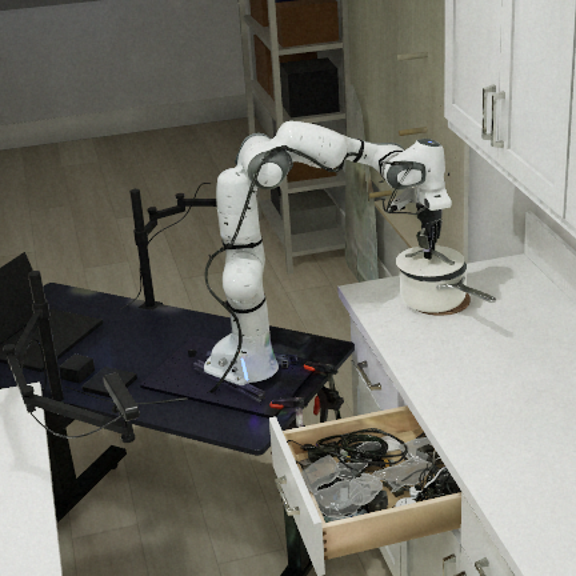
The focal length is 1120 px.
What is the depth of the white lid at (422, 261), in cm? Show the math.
Actual size ≈ 19.9 cm
Opposite edges: (396, 263), (463, 259)
Size in pixels = sqrt((463 - 396)^2 + (263 - 259)^2) = 67 px
Distance = focal length * actual size / size in pixels = 1120 * 19.9 / 67 = 332.7 cm
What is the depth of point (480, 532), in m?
2.60
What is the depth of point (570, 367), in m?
3.03
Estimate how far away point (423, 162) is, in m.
3.10
